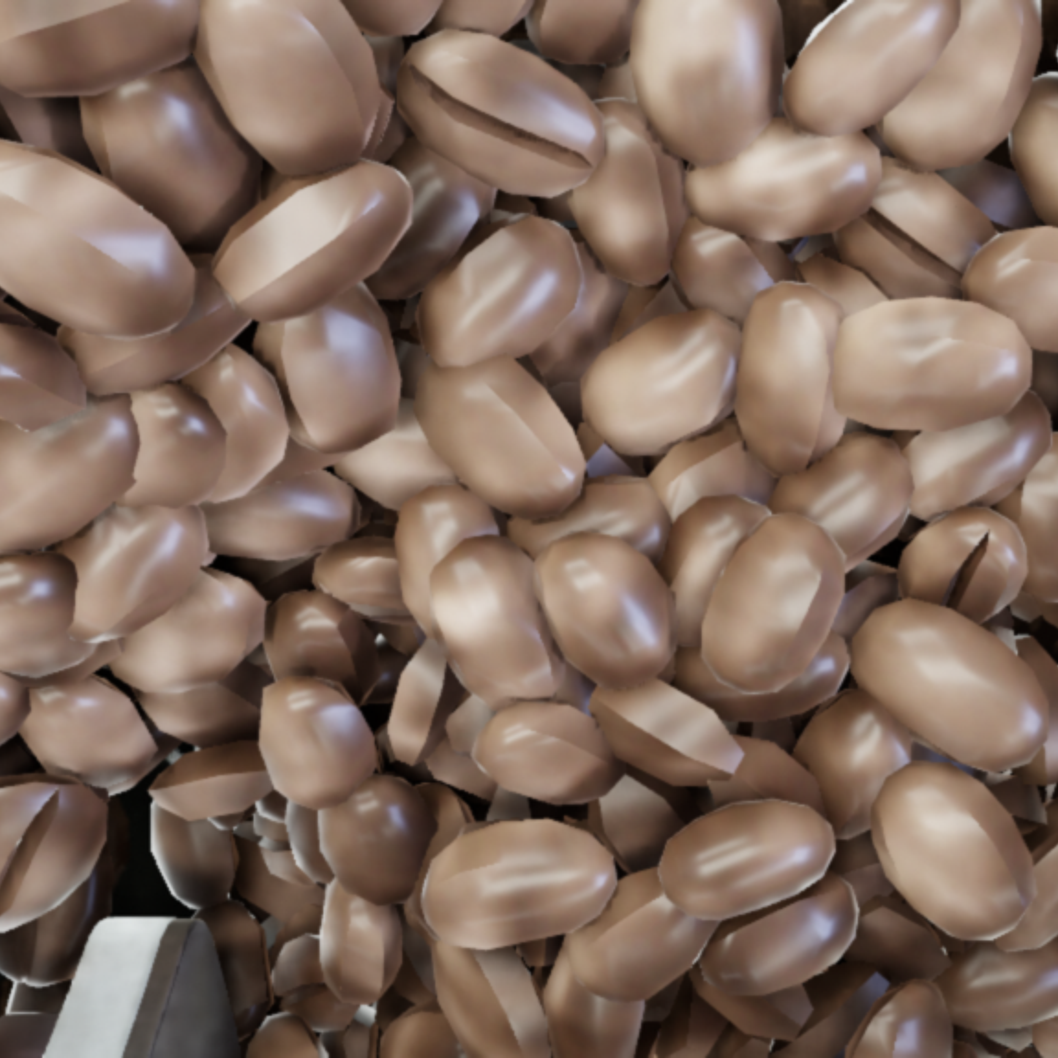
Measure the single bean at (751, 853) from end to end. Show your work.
Physical size ≈ 1.0 cm
Opposite edges: (661, 883), (831, 827)
Apparent size = √((831 − 661)² + (883 − 827)²) = 179 px
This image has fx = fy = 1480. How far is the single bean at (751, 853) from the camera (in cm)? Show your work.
Depth = focal length × physical size ÷ apparent size = 1480 × 1.0 ÷ 179 = 8.3 cm
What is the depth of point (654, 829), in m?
0.090
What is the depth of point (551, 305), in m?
0.083
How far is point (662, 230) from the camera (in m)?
0.084
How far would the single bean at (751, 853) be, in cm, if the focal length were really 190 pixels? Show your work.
Depth = focal length × physical size ÷ apparent size = 190 × 1.0 ÷ 179 = 1.1 cm
